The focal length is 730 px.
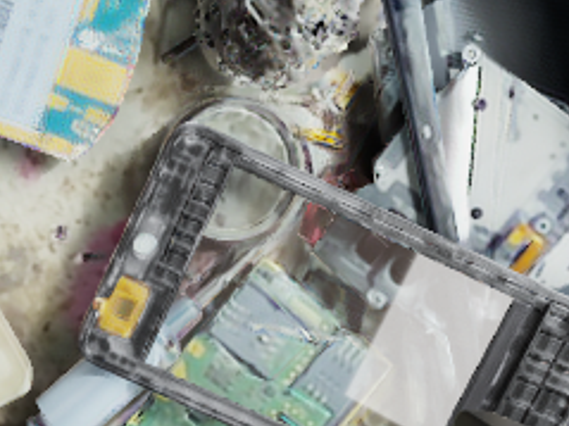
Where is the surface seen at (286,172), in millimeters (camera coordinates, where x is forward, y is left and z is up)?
(182, 1, 9)

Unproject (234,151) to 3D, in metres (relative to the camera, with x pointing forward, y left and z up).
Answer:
(0.179, 0.013, 0.015)

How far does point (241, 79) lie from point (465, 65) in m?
0.06

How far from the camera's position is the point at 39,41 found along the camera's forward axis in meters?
0.17

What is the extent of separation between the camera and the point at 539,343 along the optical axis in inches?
7.93

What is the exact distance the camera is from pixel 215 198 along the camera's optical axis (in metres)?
0.18

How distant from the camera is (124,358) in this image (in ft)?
0.57

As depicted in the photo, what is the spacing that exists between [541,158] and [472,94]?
0.079ft

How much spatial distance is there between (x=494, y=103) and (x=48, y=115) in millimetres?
112

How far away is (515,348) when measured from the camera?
0.20m

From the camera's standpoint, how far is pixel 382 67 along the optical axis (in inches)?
7.91

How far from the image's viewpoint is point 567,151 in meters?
0.21

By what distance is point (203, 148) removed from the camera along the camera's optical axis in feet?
0.59
